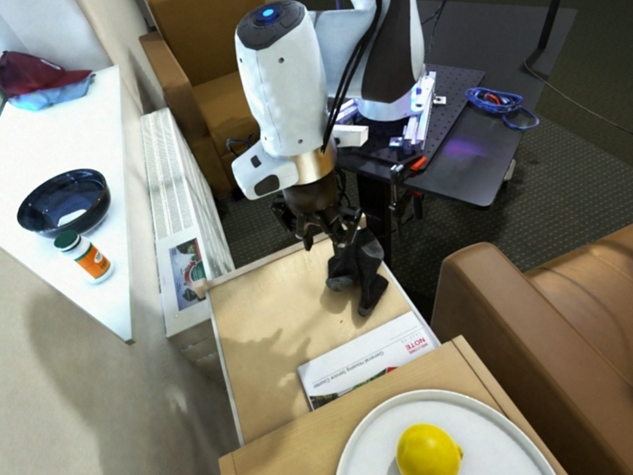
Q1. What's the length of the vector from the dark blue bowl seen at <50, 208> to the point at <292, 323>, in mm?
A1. Roughly 626 millimetres.

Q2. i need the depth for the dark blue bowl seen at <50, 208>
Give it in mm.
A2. Roughly 835 millimetres.

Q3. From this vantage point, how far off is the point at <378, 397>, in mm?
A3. Roughly 534 millimetres.

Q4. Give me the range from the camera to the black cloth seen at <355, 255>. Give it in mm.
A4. Roughly 681 millimetres.

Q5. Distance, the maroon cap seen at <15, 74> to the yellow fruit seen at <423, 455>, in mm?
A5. Roughly 1517 millimetres.

